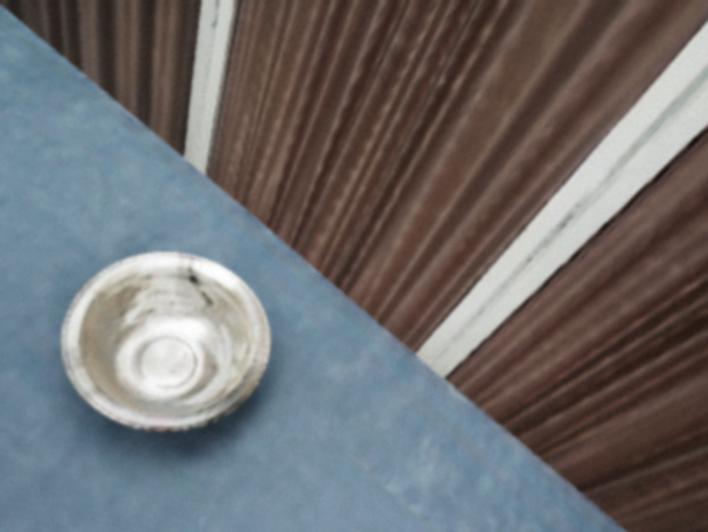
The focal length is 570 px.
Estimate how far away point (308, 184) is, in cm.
92.8
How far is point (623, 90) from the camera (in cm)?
55.7
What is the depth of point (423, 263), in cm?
85.1
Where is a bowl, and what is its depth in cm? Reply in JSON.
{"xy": [163, 331], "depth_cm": 43.5}
